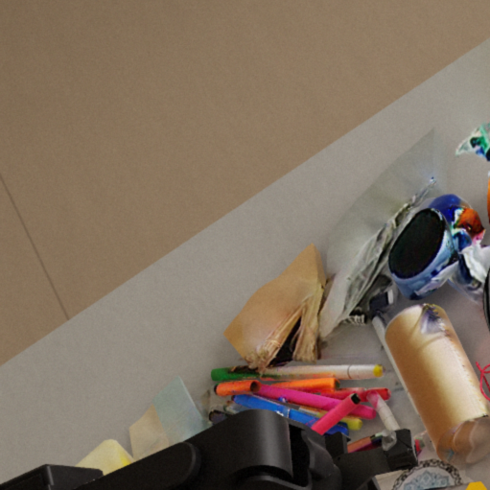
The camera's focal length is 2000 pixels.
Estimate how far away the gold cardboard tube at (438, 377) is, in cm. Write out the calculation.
Actual size ≈ 16.6 cm
Opposite edges: (405, 308), (478, 460)
Apparent size = √((478 - 405)² + (460 - 308)²) = 169 px
Distance = focal length × actual size / apparent size = 2000 × 16.6 / 169 = 196.4 cm
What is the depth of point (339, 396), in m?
1.989
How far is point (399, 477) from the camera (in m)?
1.921
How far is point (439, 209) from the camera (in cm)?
201.1
